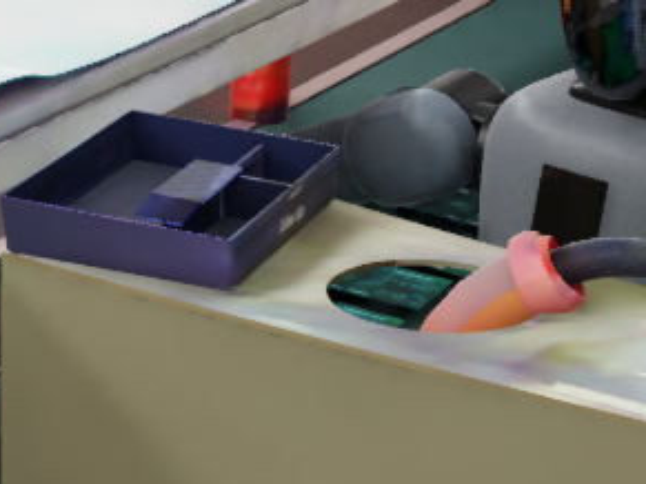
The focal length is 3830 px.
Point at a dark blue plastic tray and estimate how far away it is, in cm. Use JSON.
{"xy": [227, 194], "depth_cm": 318.3}
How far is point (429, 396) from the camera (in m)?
2.92
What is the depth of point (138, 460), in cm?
310.0
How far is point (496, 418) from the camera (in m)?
2.89
